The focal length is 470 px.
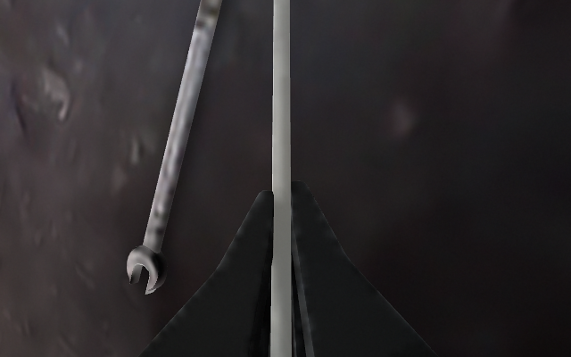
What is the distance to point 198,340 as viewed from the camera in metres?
0.059

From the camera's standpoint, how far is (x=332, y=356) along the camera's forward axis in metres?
0.052

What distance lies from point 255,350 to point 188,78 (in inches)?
5.37

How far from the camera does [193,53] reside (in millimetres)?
180

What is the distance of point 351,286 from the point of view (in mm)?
65

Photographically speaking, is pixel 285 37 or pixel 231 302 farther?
pixel 285 37

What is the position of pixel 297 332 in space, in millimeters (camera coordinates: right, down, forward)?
(2, 30, 92)

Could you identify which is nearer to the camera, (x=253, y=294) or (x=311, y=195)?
(x=253, y=294)

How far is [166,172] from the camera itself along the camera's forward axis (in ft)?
0.623

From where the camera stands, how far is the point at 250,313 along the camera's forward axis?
0.063 metres

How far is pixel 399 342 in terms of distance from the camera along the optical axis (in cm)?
5.4

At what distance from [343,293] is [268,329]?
3.7 cm

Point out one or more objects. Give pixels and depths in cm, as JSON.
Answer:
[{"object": "spanner", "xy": [146, 253], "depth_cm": 19.7}, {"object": "long off-white bar", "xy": [280, 223], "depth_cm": 10.0}]

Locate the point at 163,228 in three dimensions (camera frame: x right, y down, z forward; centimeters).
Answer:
(-5.1, 2.1, 19.4)

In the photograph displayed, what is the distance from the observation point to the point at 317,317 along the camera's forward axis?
0.192ft

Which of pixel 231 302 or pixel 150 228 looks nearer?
pixel 231 302

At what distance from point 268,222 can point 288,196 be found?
1.4 cm
